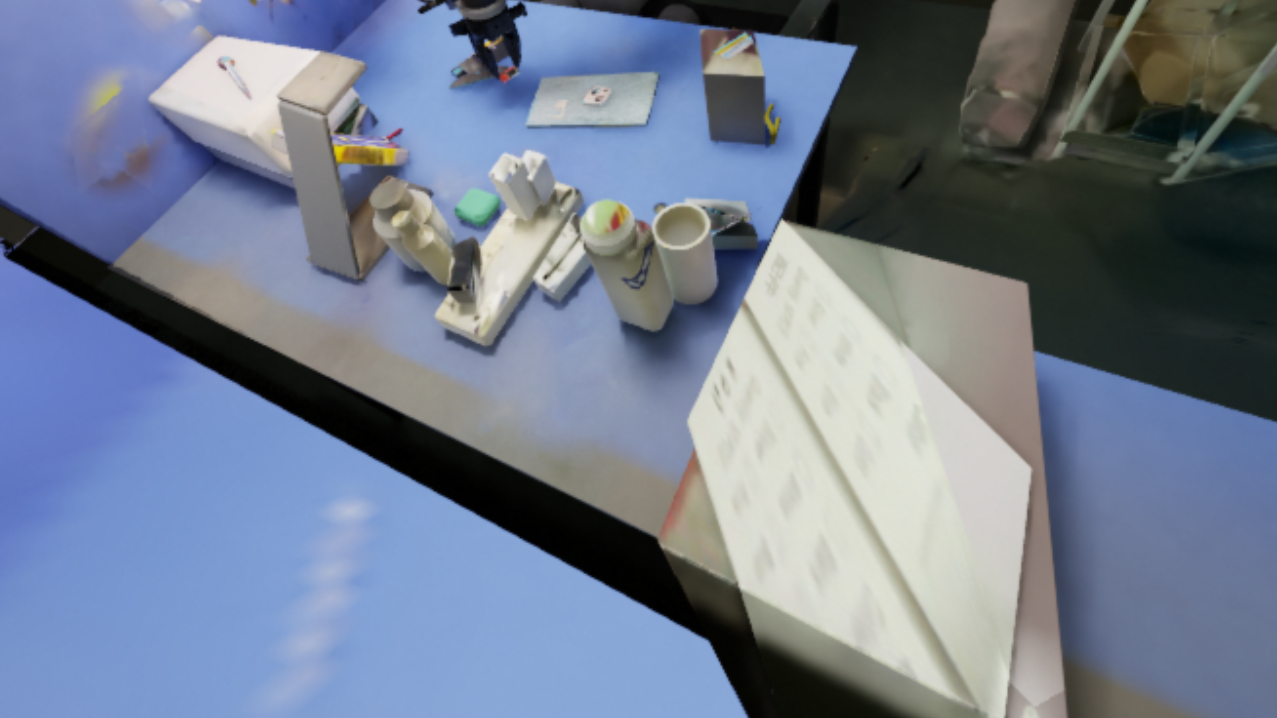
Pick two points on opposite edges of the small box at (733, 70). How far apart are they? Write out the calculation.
Actual span ≈ 12.9 cm
Edge pixels: (733, 29), (733, 141)
Span in the image = 141 − 29 = 112 px
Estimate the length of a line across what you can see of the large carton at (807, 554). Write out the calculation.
Actual span ≈ 24.7 cm
Edge pixels: (672, 567), (1050, 532)
Span in the image = √((1050 − 672)² + (567 − 532)²) = 380 px
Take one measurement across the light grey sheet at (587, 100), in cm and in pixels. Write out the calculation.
Actual span ≈ 17.9 cm
Edge pixels: (531, 103), (653, 98)
Span in the image = √((653 − 531)² + (103 − 98)²) = 122 px
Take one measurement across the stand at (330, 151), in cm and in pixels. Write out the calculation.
Actual span ≈ 25.2 cm
Edge pixels: (318, 55), (346, 274)
Span in the image = √((346 − 318)² + (274 − 55)²) = 221 px
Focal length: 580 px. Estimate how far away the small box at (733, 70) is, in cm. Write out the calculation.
Distance from the camera = focal length × actual span / span in the image = 580 × 12.9 / 112 = 66.8 cm
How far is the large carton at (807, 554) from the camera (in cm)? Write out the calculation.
Distance from the camera = focal length × actual span / span in the image = 580 × 24.7 / 380 = 37.7 cm
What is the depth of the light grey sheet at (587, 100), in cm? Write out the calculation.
Distance from the camera = focal length × actual span / span in the image = 580 × 17.9 / 122 = 85.1 cm
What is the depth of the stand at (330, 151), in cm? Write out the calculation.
Distance from the camera = focal length × actual span / span in the image = 580 × 25.2 / 221 = 66.1 cm
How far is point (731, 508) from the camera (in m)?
0.40
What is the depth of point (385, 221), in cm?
64.2
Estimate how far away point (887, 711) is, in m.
0.34
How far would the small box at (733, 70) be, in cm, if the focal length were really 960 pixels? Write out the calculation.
Distance from the camera = focal length × actual span / span in the image = 960 × 12.9 / 112 = 110.6 cm
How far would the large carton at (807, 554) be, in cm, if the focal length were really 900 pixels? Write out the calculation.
Distance from the camera = focal length × actual span / span in the image = 900 × 24.7 / 380 = 58.5 cm
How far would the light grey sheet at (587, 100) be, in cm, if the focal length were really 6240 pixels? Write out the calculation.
Distance from the camera = focal length × actual span / span in the image = 6240 × 17.9 / 122 = 915.5 cm
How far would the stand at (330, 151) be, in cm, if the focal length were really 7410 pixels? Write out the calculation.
Distance from the camera = focal length × actual span / span in the image = 7410 × 25.2 / 221 = 844.9 cm
